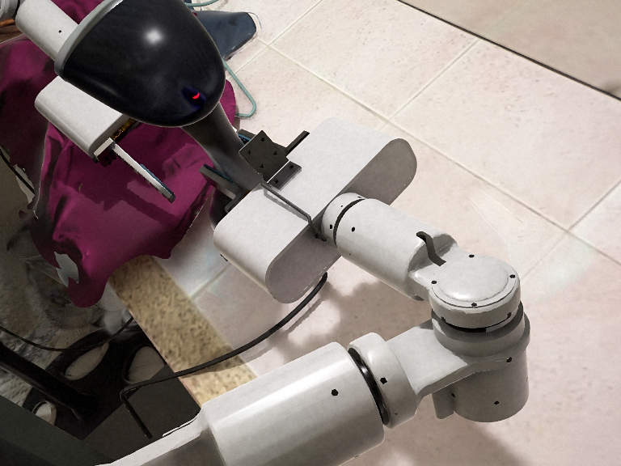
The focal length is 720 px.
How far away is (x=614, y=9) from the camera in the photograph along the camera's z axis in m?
0.674

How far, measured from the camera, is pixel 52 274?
1.852 metres

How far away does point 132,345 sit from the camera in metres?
1.911

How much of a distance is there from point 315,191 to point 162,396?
3.403 ft

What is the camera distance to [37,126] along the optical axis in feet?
3.372

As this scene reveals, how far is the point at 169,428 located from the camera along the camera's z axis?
1.436 m

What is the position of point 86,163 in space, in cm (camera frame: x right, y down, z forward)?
(-28.2, -8.8, 90.5)

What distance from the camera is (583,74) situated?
775 millimetres

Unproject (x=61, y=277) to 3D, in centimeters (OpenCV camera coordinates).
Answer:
(-53.0, 9.6, 152.8)

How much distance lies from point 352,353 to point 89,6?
832 millimetres

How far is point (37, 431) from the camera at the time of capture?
1.016m

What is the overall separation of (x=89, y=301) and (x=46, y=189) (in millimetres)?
182

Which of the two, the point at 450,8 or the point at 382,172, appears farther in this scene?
the point at 450,8

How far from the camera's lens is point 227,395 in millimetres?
440

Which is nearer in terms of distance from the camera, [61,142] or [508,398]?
[508,398]

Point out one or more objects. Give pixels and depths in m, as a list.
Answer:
- pale green hanger (247, 95): 0.966 m
- black cord (252, 344): 0.725 m

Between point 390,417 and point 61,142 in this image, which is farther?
point 61,142

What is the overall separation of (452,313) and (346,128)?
0.715 ft
